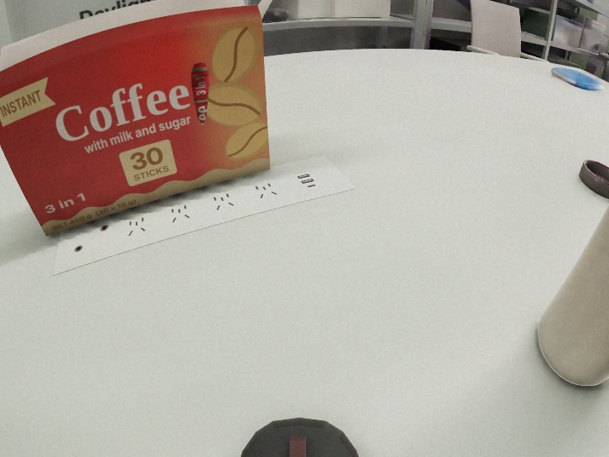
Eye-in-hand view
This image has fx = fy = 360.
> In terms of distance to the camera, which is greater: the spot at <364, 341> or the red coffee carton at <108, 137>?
It's the red coffee carton at <108, 137>.
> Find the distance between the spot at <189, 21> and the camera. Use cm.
That's 24.1 centimetres.
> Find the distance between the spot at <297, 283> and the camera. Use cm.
24.5 centimetres.
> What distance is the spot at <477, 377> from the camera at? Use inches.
The spot at <477, 377> sits about 7.2 inches away.
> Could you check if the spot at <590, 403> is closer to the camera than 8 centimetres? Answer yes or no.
No.
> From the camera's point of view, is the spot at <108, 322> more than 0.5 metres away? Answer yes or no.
No.
